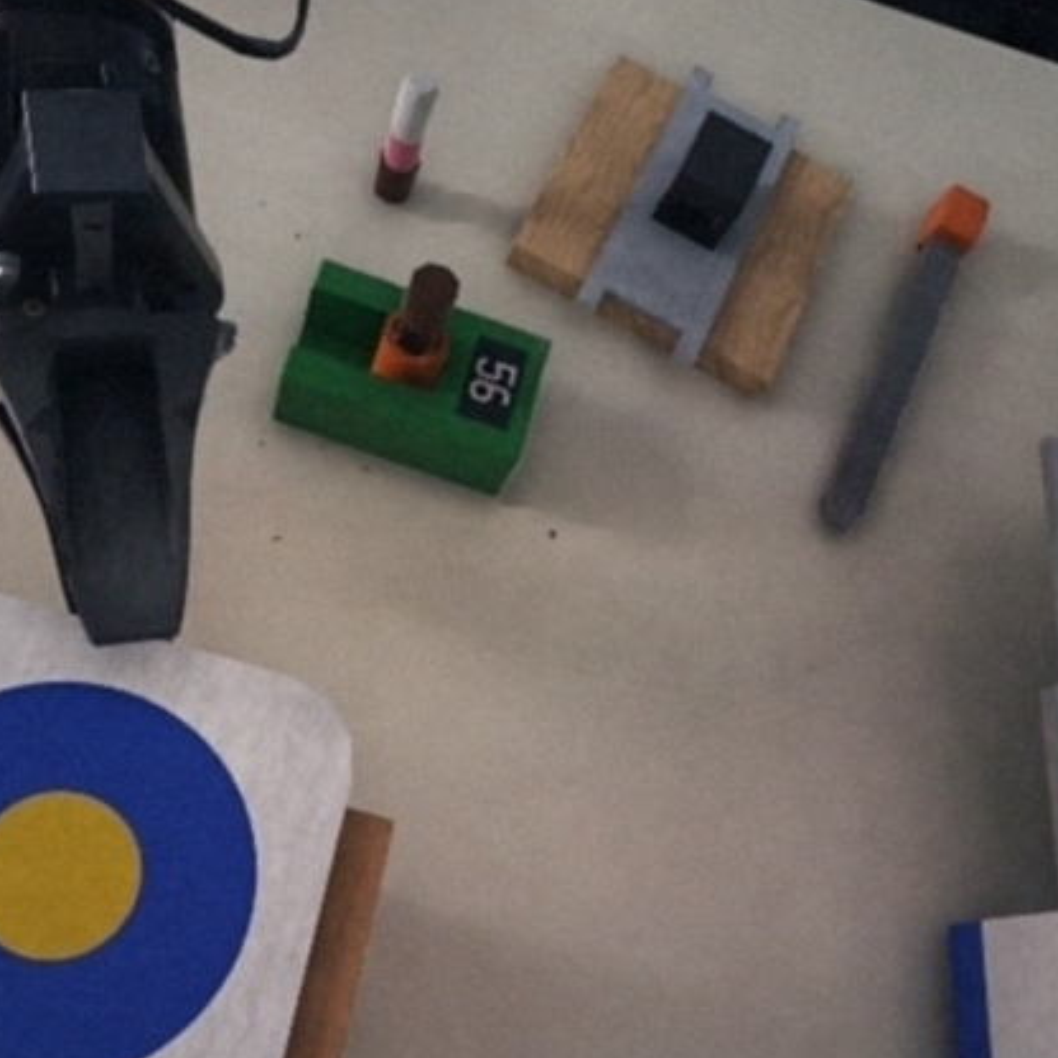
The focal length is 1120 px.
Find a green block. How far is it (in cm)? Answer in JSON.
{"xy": [479, 433], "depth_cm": 40.3}
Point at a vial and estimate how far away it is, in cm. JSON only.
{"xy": [403, 130], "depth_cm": 43.2}
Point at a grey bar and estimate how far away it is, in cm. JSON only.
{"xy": [873, 418], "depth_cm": 46.9}
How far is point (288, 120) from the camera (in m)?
0.471
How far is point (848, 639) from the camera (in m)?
0.444
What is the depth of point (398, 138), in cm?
43.6
